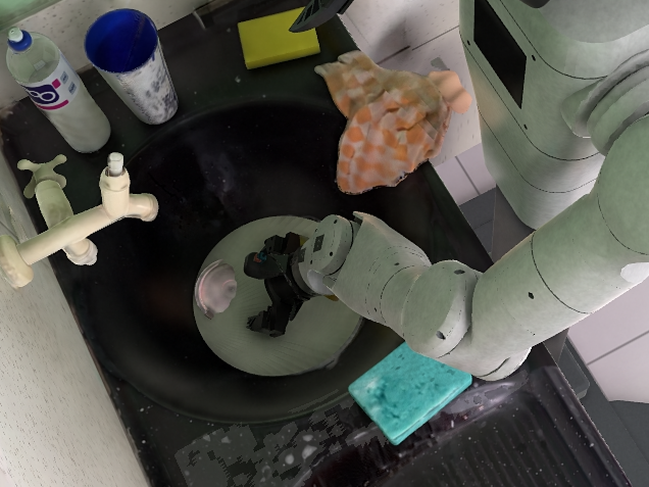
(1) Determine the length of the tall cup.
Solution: I'd guess 0.16 m.
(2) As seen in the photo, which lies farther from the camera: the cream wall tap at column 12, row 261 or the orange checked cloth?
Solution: That would be the orange checked cloth.
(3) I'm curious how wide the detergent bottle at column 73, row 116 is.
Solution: Approximately 0.07 m.
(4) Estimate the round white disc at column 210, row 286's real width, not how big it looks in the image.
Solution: 0.07 m
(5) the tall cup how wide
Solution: I'd put it at 0.08 m.
